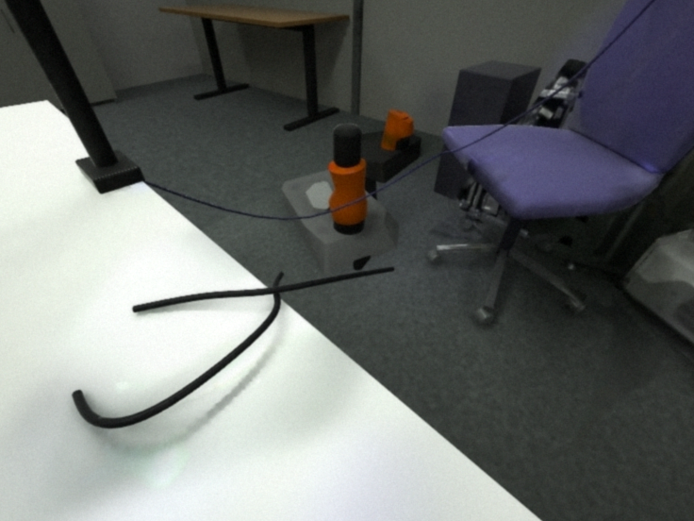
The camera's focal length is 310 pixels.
Q: What depth does the camera see the surface at (403, 301) at? Give it in cm. Answer in JSON.
A: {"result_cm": 126.0}
Q: Which has the lower depth value, the purple chair at pixel (669, 49) or the surface at (101, 483)? Answer in JSON.
A: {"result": "surface at (101, 483)"}
Q: Checking: how far is the surface at (479, 239) from my camera right now? Give it in cm. Answer in JSON.
A: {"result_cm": 156.2}
Q: Which is at a greater distance from the camera, the surface at (648, 337) or the surface at (100, 286)? Answer in JSON.
A: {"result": "surface at (648, 337)"}
Q: In this picture, how far from the camera is the surface at (59, 159)? Give it in cm. Answer in JSON.
A: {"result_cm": 51.5}
